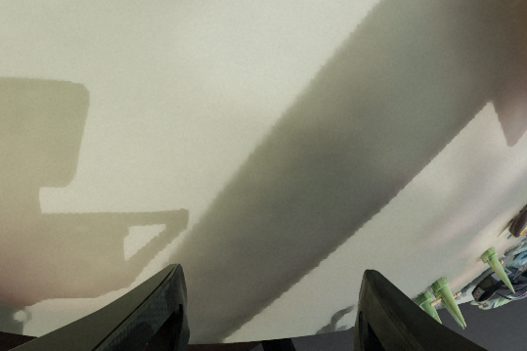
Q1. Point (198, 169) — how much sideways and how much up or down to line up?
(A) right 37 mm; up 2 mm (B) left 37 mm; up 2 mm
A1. (B) left 37 mm; up 2 mm

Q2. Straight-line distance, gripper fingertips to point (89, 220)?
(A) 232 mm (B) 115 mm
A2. (B) 115 mm

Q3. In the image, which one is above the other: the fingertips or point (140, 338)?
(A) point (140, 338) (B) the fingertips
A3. (B) the fingertips

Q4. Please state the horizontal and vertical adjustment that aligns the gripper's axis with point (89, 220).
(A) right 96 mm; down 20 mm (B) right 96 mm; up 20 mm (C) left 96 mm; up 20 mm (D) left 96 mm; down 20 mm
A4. (D) left 96 mm; down 20 mm

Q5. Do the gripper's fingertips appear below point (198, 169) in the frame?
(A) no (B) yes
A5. (B) yes

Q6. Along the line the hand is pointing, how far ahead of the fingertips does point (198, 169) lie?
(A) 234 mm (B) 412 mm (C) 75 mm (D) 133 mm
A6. (C) 75 mm

